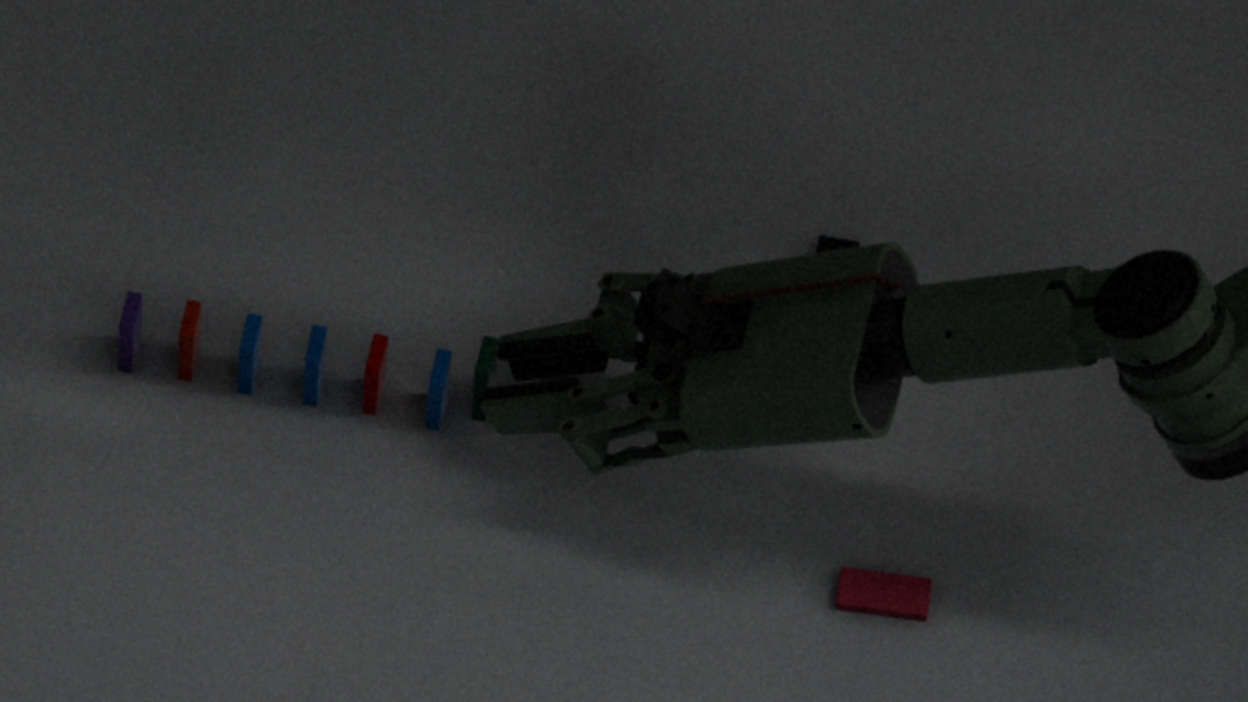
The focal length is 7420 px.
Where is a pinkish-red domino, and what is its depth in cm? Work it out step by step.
Pixel: (884, 587)
Endpoints: (837, 588), (930, 600)
Apparent size = sqrt((930 - 837)^2 + (600 - 588)^2) = 94 px
True size ≈ 4.5 cm
Depth = focal length * true size / apparent size = 7420 * 4.5 / 94 = 355.2 cm
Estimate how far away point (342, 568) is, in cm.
355.4
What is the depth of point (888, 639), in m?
3.54
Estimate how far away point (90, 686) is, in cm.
352.1
